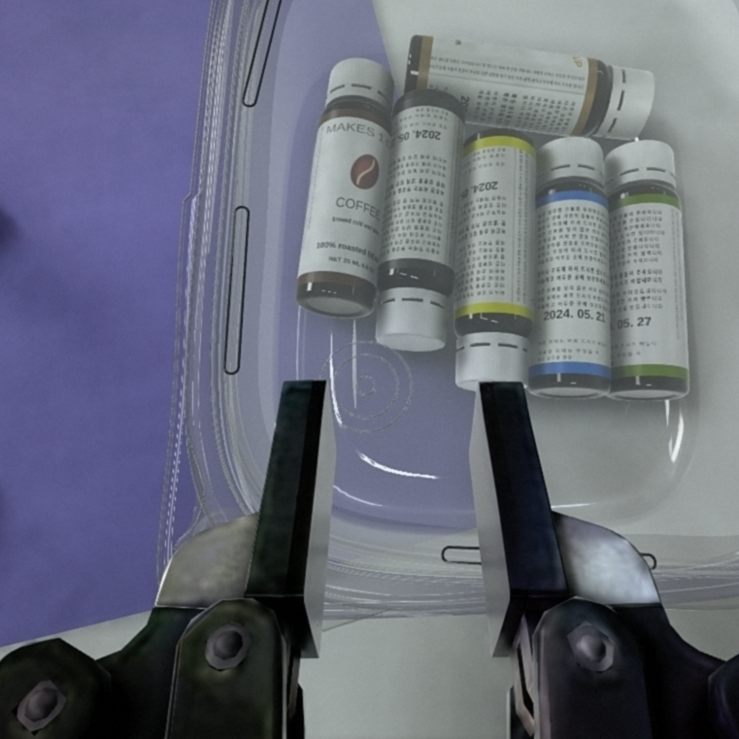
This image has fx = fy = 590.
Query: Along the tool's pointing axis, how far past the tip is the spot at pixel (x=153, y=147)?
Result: 12.9 centimetres
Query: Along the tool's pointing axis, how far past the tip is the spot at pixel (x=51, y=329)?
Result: 7.5 centimetres
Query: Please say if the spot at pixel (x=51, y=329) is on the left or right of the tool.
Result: Left
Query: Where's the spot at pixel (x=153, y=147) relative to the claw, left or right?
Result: Left
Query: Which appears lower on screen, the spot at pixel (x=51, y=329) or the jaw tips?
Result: The jaw tips
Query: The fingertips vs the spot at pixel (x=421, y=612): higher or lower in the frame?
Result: Higher
